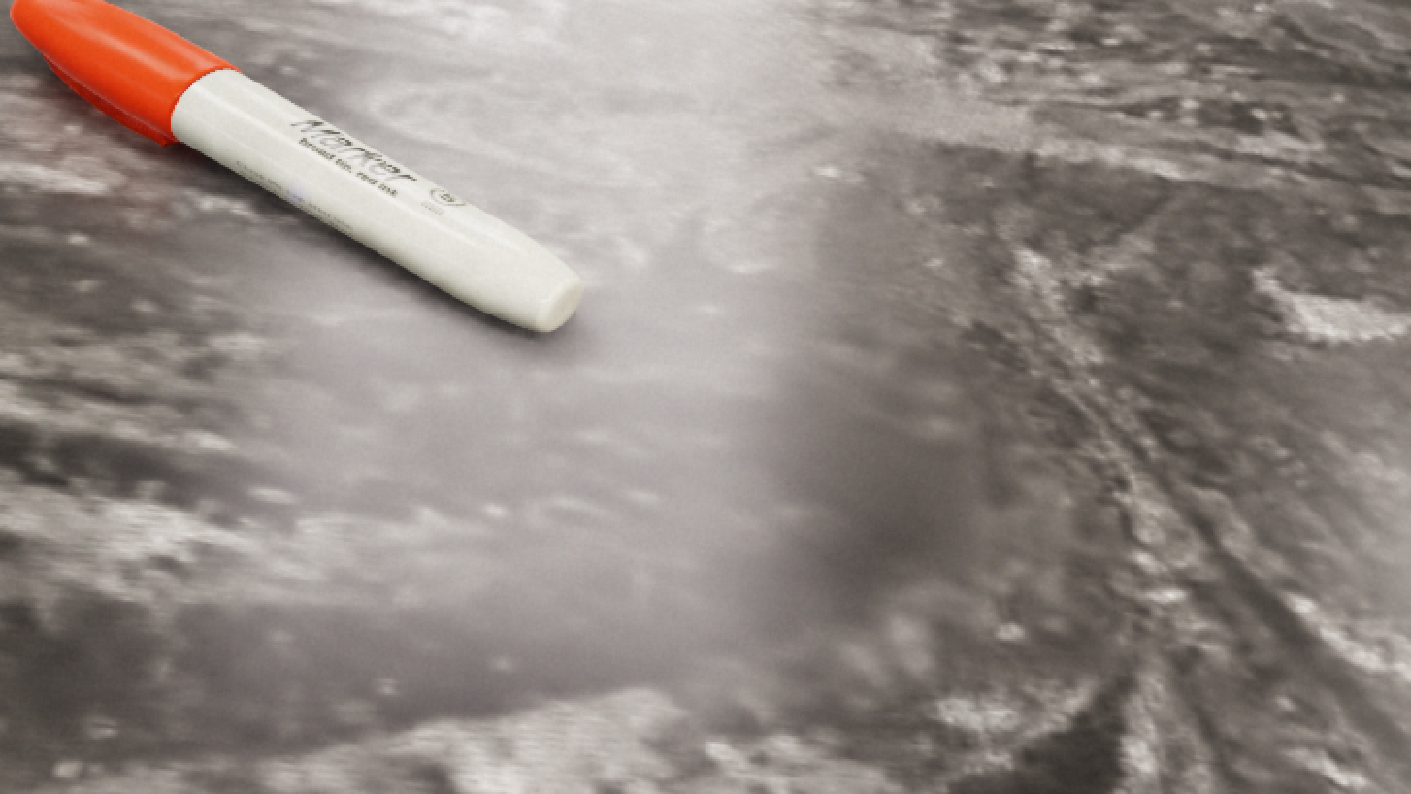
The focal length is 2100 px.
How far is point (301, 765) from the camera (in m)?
0.287
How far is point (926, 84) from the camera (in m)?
0.489
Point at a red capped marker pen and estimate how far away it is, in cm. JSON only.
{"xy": [363, 177], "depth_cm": 38.8}
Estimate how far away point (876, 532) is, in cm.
34.8
